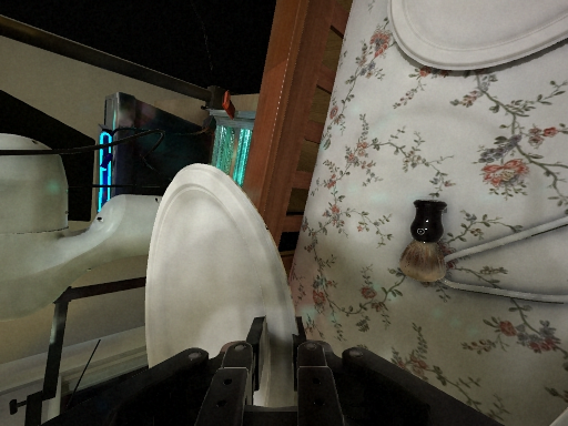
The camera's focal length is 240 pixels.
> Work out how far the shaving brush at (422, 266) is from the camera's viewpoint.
around 29.3cm
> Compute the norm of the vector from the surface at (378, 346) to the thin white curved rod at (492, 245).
around 21.8cm
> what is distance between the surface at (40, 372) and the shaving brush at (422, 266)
around 133.8cm
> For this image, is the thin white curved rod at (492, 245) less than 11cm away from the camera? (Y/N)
N
